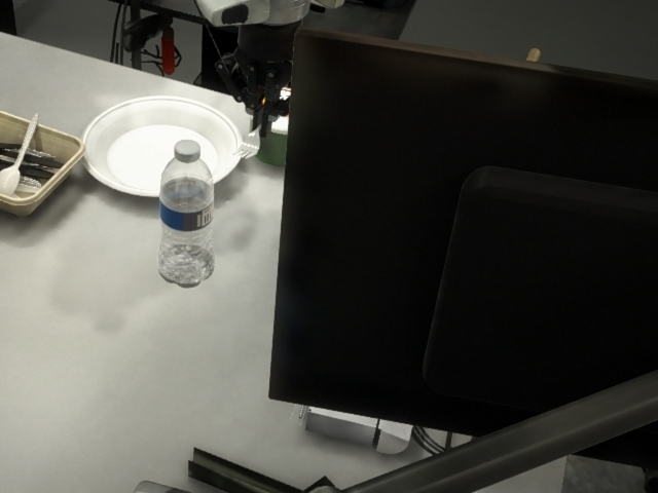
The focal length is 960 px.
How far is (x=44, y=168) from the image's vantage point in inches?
51.83

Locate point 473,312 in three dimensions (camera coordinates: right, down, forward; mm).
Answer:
(110, 51, 737)

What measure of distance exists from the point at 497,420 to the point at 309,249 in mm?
242

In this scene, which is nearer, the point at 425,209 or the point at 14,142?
the point at 425,209

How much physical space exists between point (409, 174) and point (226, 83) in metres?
0.562

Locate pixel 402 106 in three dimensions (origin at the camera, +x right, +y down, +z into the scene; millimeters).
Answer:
(51, -97, 668)

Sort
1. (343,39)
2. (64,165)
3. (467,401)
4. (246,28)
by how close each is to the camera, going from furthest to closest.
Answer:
(64,165)
(246,28)
(467,401)
(343,39)

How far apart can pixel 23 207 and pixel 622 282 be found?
2.618 ft

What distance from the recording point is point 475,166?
69.0 cm

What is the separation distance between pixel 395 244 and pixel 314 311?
10.2 cm

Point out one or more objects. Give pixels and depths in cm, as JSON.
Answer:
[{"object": "clear water bottle", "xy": [182, 228], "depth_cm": 111.5}, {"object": "white fork", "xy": [253, 144], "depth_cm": 122.8}, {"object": "white plastic spoon", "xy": [9, 182], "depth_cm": 125.3}]

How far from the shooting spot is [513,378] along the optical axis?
2.542ft

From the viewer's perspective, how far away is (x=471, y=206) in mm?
677

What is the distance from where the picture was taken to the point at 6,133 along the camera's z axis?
4.358 feet

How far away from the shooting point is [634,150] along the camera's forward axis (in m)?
0.663

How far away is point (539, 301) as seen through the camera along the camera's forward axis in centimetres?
72.1

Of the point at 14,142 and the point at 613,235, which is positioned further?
the point at 14,142

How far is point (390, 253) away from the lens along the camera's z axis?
2.464 feet
